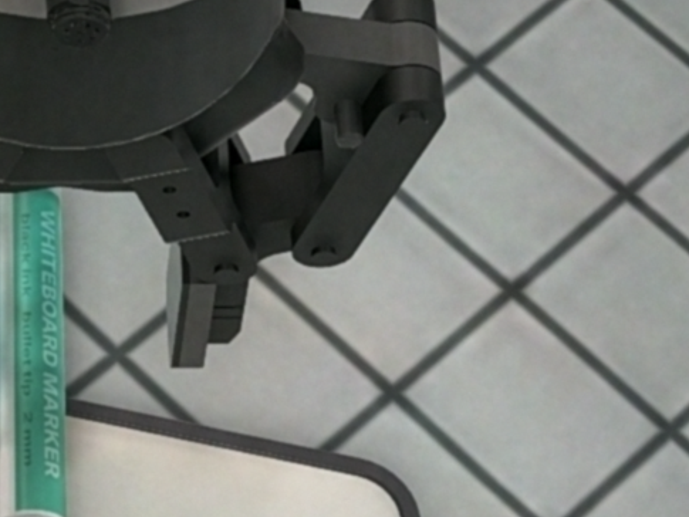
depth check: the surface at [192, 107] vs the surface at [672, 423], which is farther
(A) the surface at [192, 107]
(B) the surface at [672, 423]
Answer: B
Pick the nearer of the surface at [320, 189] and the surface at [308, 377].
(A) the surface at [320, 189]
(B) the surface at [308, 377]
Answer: A
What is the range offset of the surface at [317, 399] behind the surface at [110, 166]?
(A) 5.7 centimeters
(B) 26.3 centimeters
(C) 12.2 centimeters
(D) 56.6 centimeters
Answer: C
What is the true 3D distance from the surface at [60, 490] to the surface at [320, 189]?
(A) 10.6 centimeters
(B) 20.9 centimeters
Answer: A
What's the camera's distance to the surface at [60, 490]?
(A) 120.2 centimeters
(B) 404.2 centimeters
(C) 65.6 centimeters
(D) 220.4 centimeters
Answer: C
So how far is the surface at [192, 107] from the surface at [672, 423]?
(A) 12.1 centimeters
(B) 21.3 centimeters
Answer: B
